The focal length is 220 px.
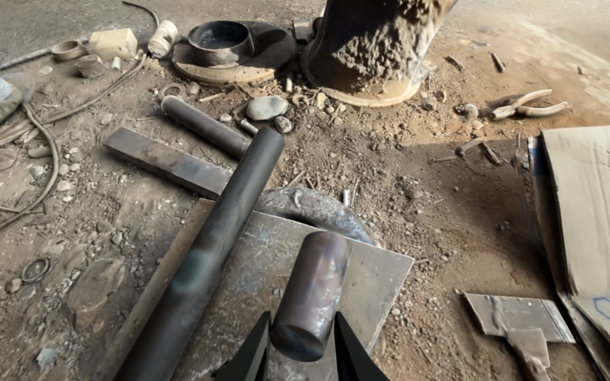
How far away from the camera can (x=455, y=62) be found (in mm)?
478

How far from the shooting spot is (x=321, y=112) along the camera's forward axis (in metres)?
0.395

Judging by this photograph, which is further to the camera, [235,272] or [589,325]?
[589,325]

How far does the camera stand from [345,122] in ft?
1.275

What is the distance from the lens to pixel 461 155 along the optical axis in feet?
1.173

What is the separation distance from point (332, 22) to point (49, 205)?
1.672ft

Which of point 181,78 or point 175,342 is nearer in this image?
point 175,342

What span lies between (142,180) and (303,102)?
11.44 inches

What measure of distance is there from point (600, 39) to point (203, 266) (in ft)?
3.356

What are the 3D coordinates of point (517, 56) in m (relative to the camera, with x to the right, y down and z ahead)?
(0.494, -0.313, 0.509)

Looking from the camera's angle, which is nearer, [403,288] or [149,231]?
[403,288]

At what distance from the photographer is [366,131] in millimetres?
380

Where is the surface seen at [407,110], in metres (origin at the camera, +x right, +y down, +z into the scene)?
(0.192, -0.150, 0.409)

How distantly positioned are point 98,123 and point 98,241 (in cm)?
23.4

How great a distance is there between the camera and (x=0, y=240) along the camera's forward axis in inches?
11.62

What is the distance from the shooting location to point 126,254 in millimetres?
280

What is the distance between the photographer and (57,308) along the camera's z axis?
0.250 m

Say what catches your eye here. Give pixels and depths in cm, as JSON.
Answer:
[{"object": "steel bar", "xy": [206, 180], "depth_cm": 30.1}, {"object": "dark round rod", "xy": [201, 123], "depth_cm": 35.1}, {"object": "hatchet", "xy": [489, 311], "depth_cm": 24.3}, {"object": "dark metal pipe", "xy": [248, 182], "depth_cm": 16.2}]
